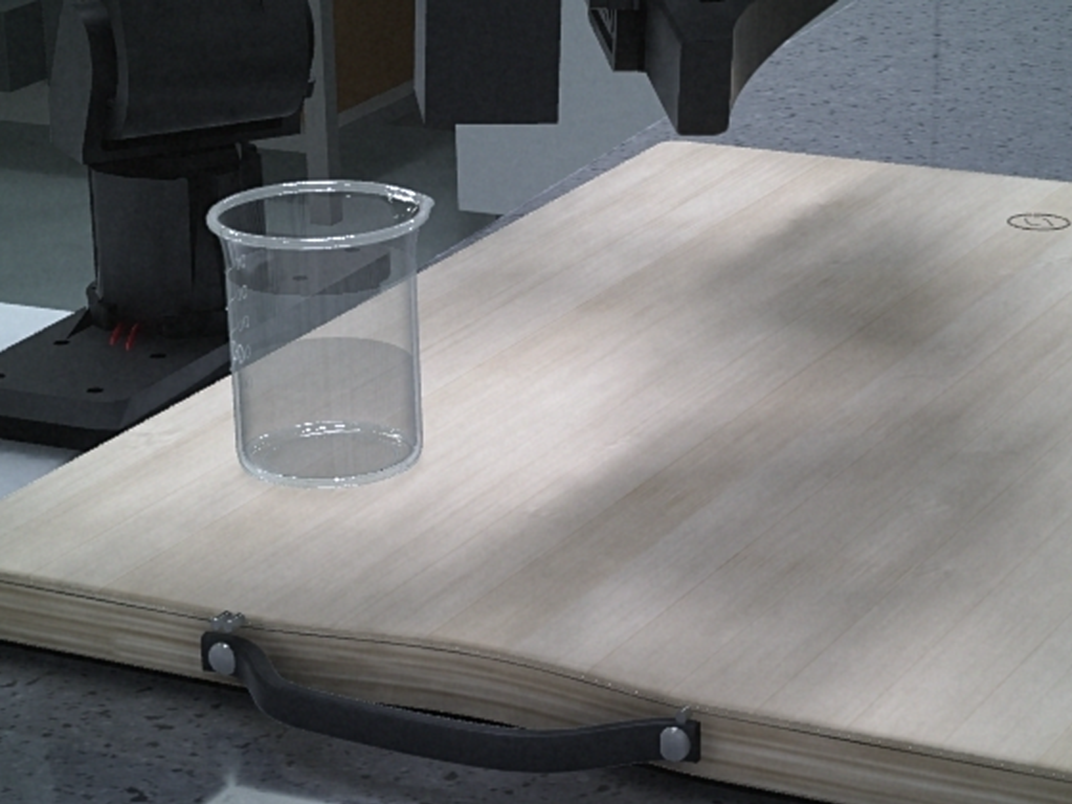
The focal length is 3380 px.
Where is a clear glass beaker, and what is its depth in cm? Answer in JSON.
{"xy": [299, 265], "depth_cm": 73.3}
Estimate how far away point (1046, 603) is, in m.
0.68
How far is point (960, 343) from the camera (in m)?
0.84
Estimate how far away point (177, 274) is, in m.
1.20
